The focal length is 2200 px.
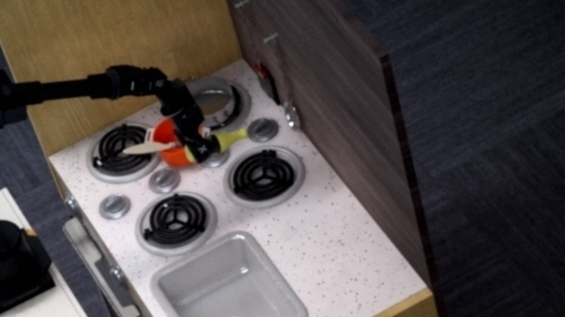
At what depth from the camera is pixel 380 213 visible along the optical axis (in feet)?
11.451

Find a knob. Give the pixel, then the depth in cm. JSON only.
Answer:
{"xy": [116, 208], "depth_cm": 367.0}

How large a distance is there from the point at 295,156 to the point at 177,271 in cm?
28.7

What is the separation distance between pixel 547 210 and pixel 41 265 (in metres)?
1.160

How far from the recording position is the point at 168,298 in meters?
3.581

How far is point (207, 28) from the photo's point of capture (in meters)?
3.790

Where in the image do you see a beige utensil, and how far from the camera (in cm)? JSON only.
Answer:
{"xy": [142, 146], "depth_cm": 367.7}

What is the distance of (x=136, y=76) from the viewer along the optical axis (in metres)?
3.454

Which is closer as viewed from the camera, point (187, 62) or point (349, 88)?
point (349, 88)

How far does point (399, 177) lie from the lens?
3.269 m

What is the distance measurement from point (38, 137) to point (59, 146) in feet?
0.162

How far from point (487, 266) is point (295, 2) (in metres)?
1.062

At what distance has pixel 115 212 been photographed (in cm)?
366.8

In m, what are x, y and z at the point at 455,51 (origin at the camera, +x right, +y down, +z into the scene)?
(0.365, -0.225, 4.642)

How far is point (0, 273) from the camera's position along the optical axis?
3526 mm

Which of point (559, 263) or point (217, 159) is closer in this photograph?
point (217, 159)

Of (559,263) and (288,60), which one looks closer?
(288,60)

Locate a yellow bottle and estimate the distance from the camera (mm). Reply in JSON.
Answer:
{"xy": [221, 138], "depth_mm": 3587}

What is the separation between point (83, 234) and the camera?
3820 mm

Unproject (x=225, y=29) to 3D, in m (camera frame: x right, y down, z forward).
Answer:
(-0.100, -0.224, 3.811)

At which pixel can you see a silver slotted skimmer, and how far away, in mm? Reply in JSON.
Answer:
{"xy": [291, 112], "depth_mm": 3690}
